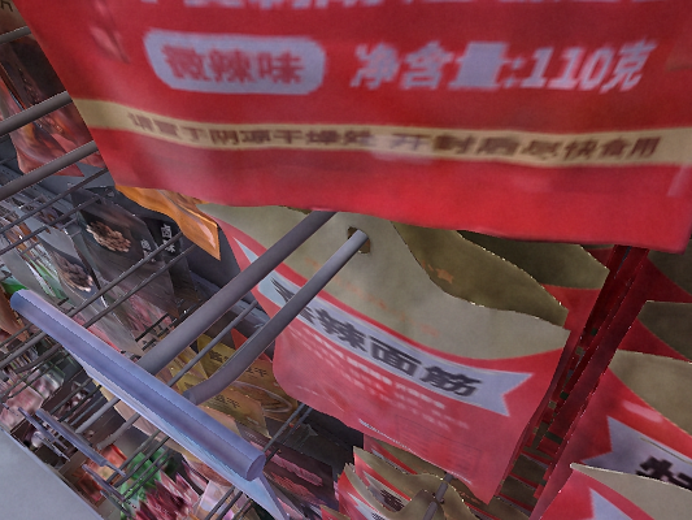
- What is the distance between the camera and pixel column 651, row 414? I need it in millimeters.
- 215mm
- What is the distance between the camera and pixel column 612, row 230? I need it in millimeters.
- 132mm
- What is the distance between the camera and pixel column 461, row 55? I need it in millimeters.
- 103mm
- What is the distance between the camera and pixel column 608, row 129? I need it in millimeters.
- 115mm
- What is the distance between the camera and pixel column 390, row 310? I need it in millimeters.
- 245mm
